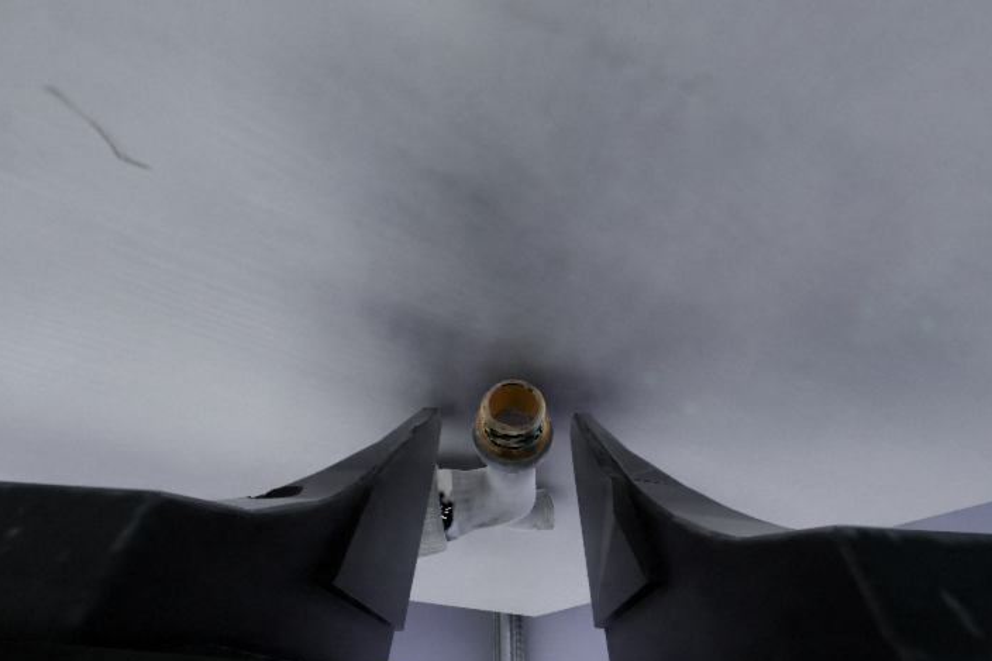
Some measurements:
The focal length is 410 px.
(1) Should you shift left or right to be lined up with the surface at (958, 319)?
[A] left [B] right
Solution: [B]
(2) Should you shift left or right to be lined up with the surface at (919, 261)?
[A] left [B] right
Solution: [B]
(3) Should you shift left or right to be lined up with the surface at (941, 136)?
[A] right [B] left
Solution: [A]
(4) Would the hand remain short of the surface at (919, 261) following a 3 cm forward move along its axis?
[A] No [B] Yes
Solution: [A]
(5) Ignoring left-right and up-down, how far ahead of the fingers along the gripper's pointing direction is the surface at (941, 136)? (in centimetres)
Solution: 1.2 cm
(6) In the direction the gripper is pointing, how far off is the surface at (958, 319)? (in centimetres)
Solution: 1.4 cm
